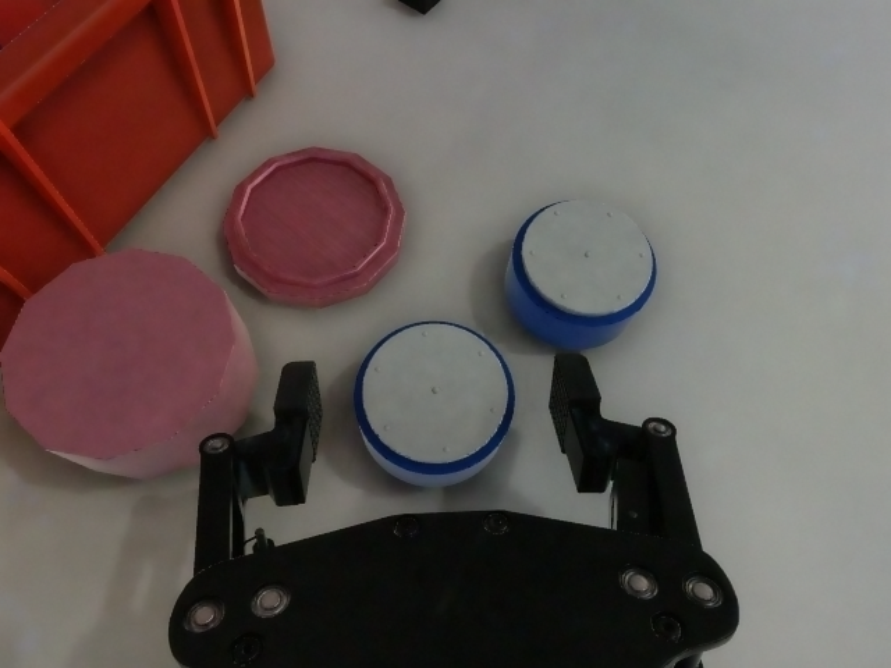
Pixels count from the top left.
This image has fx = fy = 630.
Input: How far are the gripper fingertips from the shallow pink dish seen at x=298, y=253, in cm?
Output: About 7 centimetres
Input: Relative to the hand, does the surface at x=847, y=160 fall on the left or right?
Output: Right
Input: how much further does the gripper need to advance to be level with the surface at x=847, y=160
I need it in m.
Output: About 0.10 metres
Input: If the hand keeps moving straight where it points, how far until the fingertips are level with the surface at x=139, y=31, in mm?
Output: About 72 millimetres
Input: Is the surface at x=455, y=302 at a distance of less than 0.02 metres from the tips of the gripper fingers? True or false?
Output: False
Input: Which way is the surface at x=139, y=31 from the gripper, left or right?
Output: Left
